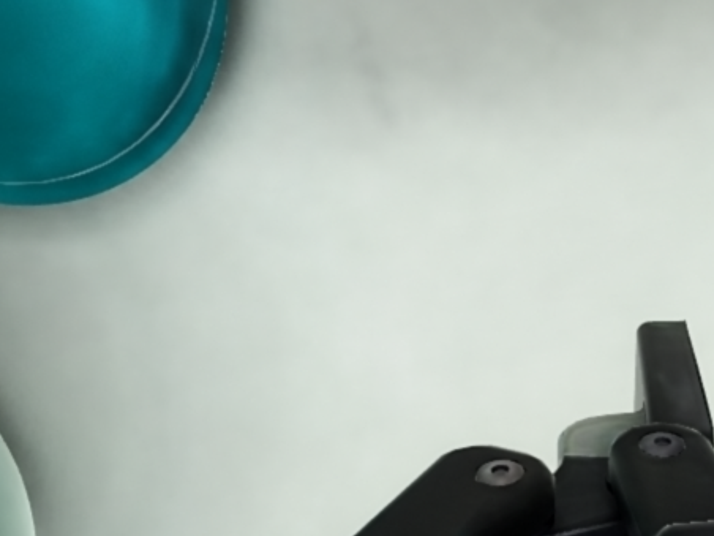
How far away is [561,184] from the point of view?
9.76 inches

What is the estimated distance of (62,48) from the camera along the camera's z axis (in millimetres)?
253

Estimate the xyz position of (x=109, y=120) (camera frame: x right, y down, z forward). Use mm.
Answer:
(-52, -31, 251)

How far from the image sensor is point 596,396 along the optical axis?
0.265 m

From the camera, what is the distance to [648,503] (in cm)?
10.8

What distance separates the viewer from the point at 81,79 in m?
0.255

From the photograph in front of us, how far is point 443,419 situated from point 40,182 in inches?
4.20

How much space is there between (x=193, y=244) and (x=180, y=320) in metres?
0.020

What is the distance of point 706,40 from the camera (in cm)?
23.1

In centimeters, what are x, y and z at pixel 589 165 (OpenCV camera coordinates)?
(5.2, -2.3, 24.5)

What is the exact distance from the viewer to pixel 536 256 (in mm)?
255

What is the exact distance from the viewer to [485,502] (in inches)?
4.42

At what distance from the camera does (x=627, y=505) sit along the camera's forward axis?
11.1cm

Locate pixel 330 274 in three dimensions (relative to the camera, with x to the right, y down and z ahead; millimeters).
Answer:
(-6, 2, 265)
